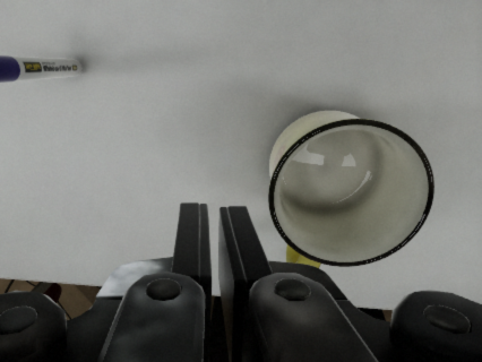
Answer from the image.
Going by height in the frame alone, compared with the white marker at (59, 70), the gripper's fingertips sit lower.
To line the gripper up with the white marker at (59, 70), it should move 4.1 inches to the left and 1.5 inches up.
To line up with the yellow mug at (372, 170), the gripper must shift right.
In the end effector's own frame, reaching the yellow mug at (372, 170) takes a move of 5.5 inches to the right, 1.5 inches down and 7.8 inches forward.
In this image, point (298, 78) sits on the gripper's right.
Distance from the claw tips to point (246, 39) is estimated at 9.3 inches.
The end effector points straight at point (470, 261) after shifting 9.2 inches to the right and 4.6 inches down.
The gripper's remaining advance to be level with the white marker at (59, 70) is 7.9 inches.
